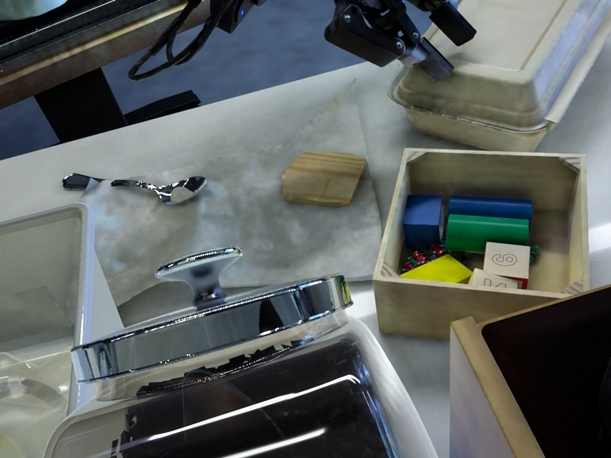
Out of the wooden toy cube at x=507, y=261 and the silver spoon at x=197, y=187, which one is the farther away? the silver spoon
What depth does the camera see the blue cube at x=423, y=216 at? 474 mm
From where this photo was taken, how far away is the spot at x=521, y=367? 202 mm
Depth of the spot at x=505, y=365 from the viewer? 203 mm
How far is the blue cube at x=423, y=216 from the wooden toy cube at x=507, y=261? 73 mm
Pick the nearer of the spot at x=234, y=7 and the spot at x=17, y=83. the spot at x=234, y=7
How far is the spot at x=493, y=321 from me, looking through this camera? 215 mm
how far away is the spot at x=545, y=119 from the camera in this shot 505 mm
